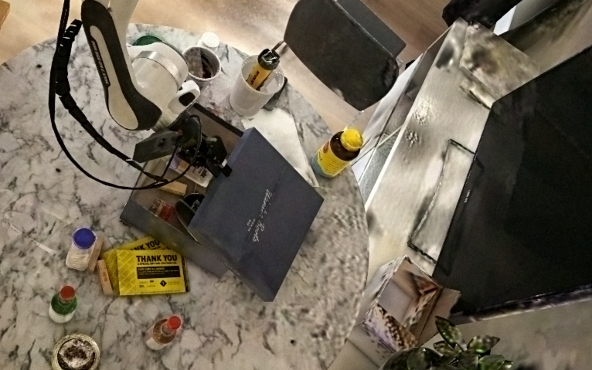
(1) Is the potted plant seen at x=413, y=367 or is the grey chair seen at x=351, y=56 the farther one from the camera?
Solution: grey chair
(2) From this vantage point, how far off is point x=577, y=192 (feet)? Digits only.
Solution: 4.8
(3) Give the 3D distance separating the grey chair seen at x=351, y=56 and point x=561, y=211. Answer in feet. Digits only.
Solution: 2.7
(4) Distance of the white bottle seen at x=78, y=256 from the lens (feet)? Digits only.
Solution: 3.8
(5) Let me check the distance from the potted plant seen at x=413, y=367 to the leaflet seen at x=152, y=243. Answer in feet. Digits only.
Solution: 2.1
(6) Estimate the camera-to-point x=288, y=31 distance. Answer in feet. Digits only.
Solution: 6.8
